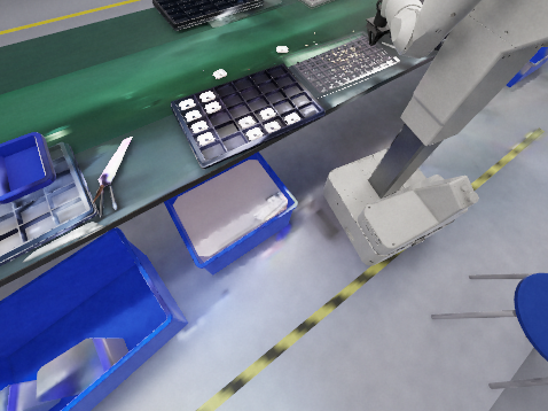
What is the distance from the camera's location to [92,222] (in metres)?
0.78

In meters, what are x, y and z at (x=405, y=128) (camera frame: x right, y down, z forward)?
(0.529, -0.325, 1.012)

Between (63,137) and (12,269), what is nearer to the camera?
(12,269)

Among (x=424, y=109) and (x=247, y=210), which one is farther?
(x=247, y=210)

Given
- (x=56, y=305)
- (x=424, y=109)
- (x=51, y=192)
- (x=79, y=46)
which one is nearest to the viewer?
(x=51, y=192)

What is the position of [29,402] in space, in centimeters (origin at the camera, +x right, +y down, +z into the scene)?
(-84.0, 64.6, 113.1)

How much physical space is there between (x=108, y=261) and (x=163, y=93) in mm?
796

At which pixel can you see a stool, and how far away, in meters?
(547, 315), 0.981 meters

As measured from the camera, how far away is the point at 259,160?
1.42 metres

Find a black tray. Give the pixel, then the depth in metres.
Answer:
[265,95], 0.949 metres

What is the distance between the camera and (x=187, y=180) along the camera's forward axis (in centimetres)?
83.3

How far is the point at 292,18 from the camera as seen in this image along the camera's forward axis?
46.73 inches

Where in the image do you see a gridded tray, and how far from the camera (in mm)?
(313, 87), 977 mm

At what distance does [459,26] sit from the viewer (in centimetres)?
62.6

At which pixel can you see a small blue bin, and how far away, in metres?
(6, 172), 0.793 metres

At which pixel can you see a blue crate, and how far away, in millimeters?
[71,302], 1360 millimeters

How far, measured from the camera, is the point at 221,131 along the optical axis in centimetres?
88.8

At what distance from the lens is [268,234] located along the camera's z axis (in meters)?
1.49

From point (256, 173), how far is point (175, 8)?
0.88m

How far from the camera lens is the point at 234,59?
1.06 metres

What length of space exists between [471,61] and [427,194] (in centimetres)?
56.3

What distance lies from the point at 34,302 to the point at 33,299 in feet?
0.10
